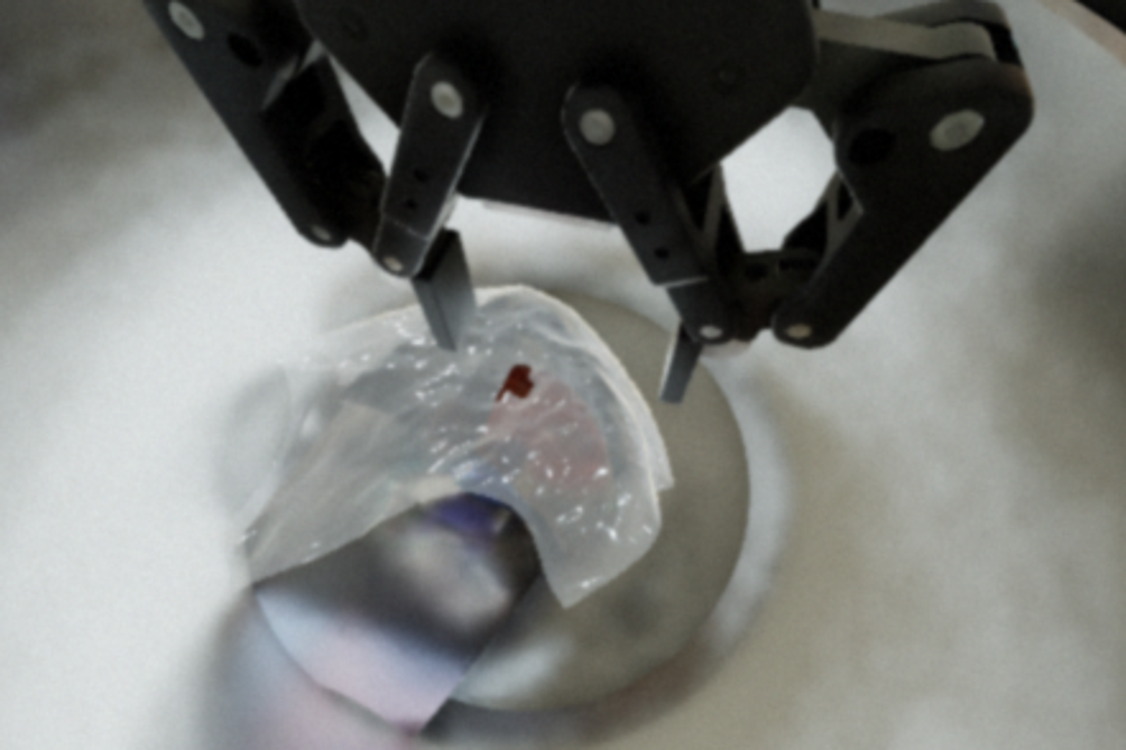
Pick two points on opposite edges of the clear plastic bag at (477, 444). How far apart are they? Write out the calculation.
True size ≈ 15.3 cm
Edge pixels: (263, 614), (604, 344)
Size in the image = √((604 - 263)² + (614 - 344)²) = 435 px
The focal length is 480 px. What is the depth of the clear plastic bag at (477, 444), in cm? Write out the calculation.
Distance from the camera = focal length · true size / size in the image = 480 · 15.3 / 435 = 16.9 cm
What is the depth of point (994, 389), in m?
0.096
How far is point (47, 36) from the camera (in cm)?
10.4
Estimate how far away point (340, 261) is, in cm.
20.2
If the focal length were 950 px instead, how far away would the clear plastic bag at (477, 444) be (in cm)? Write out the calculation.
Distance from the camera = focal length · true size / size in the image = 950 · 15.3 / 435 = 33.4 cm
